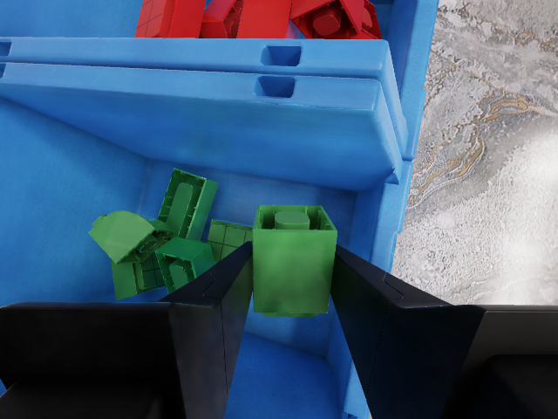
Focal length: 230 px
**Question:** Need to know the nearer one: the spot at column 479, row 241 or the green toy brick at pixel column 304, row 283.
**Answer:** the green toy brick at pixel column 304, row 283

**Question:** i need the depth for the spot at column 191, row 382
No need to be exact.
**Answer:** 4 cm

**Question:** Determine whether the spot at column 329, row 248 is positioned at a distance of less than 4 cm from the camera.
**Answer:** nope

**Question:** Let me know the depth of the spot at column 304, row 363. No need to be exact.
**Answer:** 16 cm

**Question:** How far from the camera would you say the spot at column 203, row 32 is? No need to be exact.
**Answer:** 16 cm

